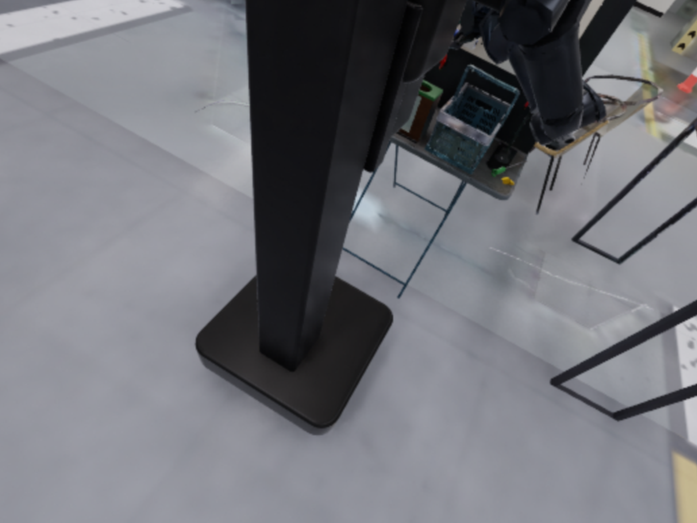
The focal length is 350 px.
- How far into the scene is the spot at pixel (341, 402), counting from the camera?
[A] 256.1 cm
[B] 119.8 cm
- [B] 119.8 cm
- What distance separates the spot at pixel (265, 166) from the camera?
[A] 39.4 cm
[B] 24.8 cm
[C] 62.8 cm
[D] 100.0 cm
- [C] 62.8 cm
- I'm trying to tell which is farther from the camera, the spot at pixel (528, 141) or the spot at pixel (276, 10).
[A] the spot at pixel (276, 10)
[B] the spot at pixel (528, 141)
- [B] the spot at pixel (528, 141)
- In this picture, how far from the camera is the spot at pixel (392, 96)?
[A] 134.7 cm
[B] 91.1 cm
[C] 61.6 cm
- [C] 61.6 cm
